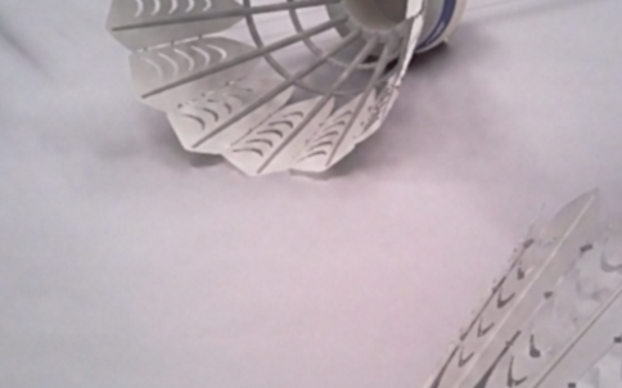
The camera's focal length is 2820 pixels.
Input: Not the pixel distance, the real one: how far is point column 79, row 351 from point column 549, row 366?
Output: approximately 143 mm
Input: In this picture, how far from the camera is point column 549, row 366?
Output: approximately 312 mm
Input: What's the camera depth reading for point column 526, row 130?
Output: approximately 516 mm
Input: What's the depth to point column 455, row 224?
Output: approximately 476 mm
